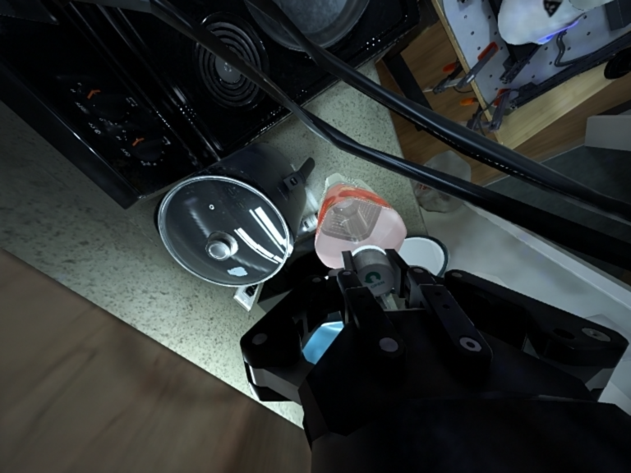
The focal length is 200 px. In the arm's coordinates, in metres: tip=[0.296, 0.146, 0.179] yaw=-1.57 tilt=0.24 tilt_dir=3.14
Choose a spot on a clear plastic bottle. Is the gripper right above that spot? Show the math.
Clear plastic bottle: at (363, 222)
Going straight down, the gripper lands at: (341, 175)
Error right in the image ~ 0.000 m
Error up in the image ~ 0.025 m (as if seen from straight overhead; perspective puts the point's pixel below the landing spot)
Image right, in the arm's axes = (cos(yaw), sin(yaw)) = (cos(-1.57), sin(-1.57)) = (0.001, -1.000)
Image up, in the arm's axes = (-sin(yaw), cos(yaw)) = (1.000, 0.001)
Move = error right * image right + error up * image up = 0.000 * (0.001, -1.000) + 0.025 * (1.000, 0.001) = (0.025, 0.000) m
Goal = tip + move = (0.296, 0.146) + (0.025, 0.000) = (0.321, 0.146) m
Distance to move = sqrt(0.025**2 + 0.000**2) = 0.025 m
Lined up (within 0.02 m)? 0.025 >= 0.02, so no
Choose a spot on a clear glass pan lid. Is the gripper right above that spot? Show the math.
Clear glass pan lid: at (248, 248)
Going straight down, the gripper lands at: (341, 175)
Error right in the image ~ -0.200 m
Error up in the image ~ -0.115 m
Image right, in the arm's axes = (cos(yaw), sin(yaw)) = (cos(-1.57), sin(-1.57)) = (0.001, -1.000)
Image up, in the arm's axes = (-sin(yaw), cos(yaw)) = (1.000, 0.001)
Move = error right * image right + error up * image up = -0.200 * (0.001, -1.000) + (-0.115) * (1.000, 0.001) = (-0.115, 0.200) m
Goal = tip + move = (0.296, 0.146) + (-0.115, 0.200) = (0.181, 0.346) m
Distance to move = sqrt((-0.115)**2 + 0.200**2) = 0.231 m
Lined up (within 0.02 m)? 0.231 >= 0.02, so no
